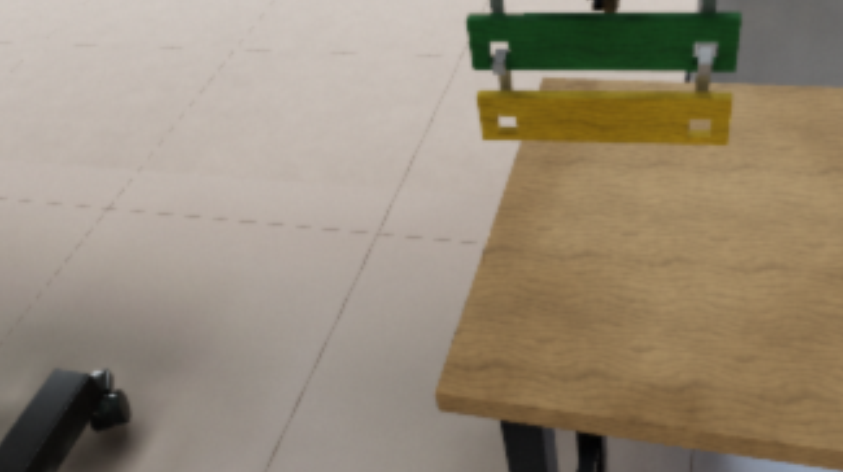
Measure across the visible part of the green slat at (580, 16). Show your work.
True size ~ 16.0 cm
Edges: (466, 16), (741, 16)
Apparent size = 741 - 466 = 275 px
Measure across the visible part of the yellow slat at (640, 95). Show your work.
True size ~ 15.9 cm
Edges: (477, 95), (730, 95)
Apparent size = 730 - 477 = 253 px
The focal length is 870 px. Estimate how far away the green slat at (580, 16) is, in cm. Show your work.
Depth = focal length * true size / apparent size = 870 * 16.0 / 275 = 50.6 cm
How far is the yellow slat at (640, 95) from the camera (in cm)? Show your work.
Depth = focal length * true size / apparent size = 870 * 15.9 / 253 = 54.7 cm
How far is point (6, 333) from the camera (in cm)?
156.7
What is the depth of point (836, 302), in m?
0.566
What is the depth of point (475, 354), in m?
0.577
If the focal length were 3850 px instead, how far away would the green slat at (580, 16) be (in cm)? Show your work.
Depth = focal length * true size / apparent size = 3850 * 16.0 / 275 = 224.0 cm
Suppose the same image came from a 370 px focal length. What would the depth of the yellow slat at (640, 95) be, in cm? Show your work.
Depth = focal length * true size / apparent size = 370 * 15.9 / 253 = 23.3 cm
